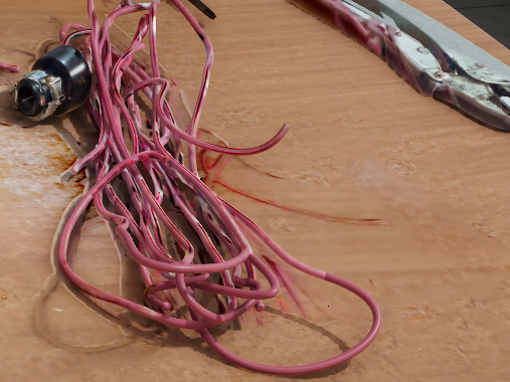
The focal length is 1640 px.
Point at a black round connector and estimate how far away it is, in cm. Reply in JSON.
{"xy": [40, 87], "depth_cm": 83.7}
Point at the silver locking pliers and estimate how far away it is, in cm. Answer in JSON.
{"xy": [431, 66], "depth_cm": 98.7}
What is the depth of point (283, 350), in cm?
72.4
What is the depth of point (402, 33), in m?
1.021
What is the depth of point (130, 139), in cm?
85.7
